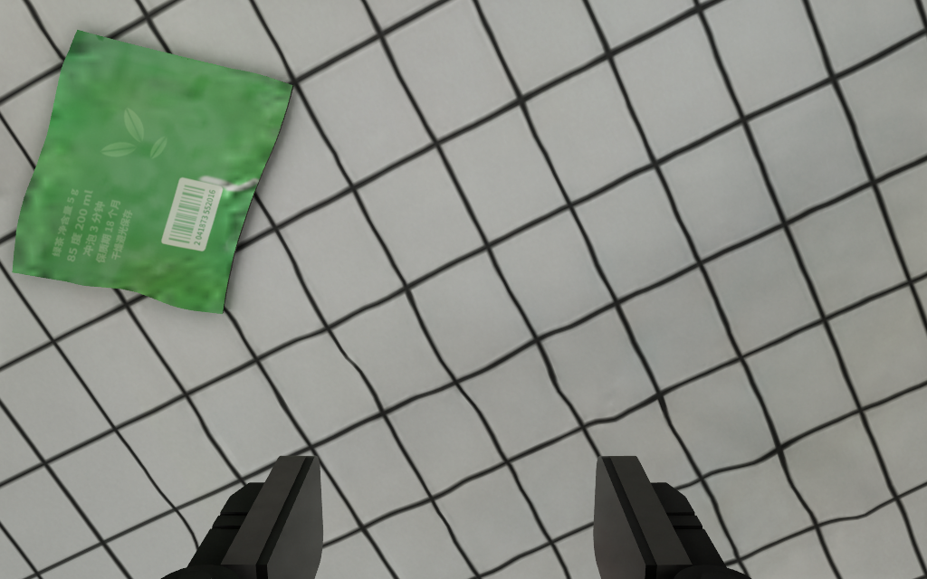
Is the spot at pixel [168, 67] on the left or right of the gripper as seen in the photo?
Left.
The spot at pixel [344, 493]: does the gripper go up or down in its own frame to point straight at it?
Down.
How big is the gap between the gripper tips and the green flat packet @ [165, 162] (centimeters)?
21.8 centimeters.
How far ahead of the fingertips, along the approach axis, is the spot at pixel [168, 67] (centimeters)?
17.8 centimeters.
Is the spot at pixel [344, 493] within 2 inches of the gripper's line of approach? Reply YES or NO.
NO.
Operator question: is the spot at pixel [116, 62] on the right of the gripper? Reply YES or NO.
NO.
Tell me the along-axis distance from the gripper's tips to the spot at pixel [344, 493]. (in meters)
0.188 meters.
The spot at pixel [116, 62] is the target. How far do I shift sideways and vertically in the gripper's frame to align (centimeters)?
Left by 13.3 centimeters and up by 8.8 centimeters.
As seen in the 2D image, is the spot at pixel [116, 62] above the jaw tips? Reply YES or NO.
YES.
